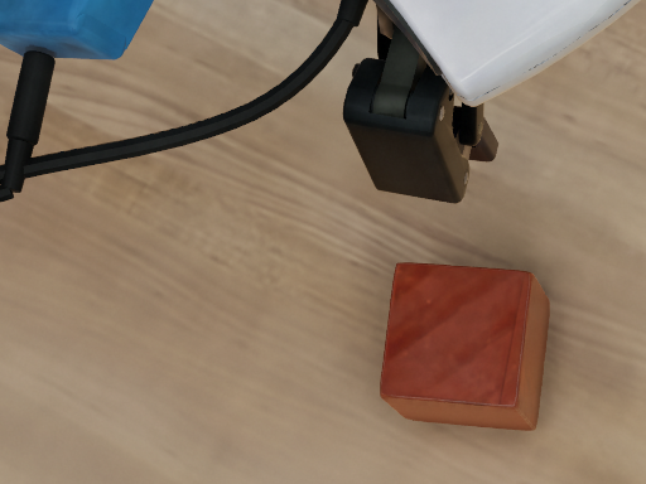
**At what distance from the camera does the red cube at 454,333 appear, in centimeters? Round it.**
74

**distance camera point 261,300
Report lengths in centimeters. Round it.**
81

**What's the camera depth reading for point 309,150, in centimeters? Round it.**
82

**Which one is more distant from the lens: point 644,15 or point 123,34?**
point 644,15

**For the log: distance between the red cube at 454,333 and point 446,454, in centimeters? Round it.**
6

**Are the camera and point 446,454 separated by more than 100 cm? Return a boolean.**
False

